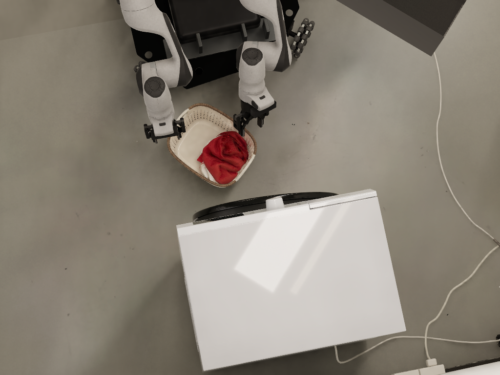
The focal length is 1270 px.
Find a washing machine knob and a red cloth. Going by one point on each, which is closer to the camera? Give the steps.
Washing machine knob: pixel (274, 205), depth ≈ 373.4 cm
Red cloth: pixel (223, 147), depth ≈ 450.8 cm
Compare the depths: 373.4 < 450.8
Closer: washing machine knob
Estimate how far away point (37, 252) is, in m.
4.514
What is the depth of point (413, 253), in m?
4.566
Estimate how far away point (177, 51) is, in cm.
412.8
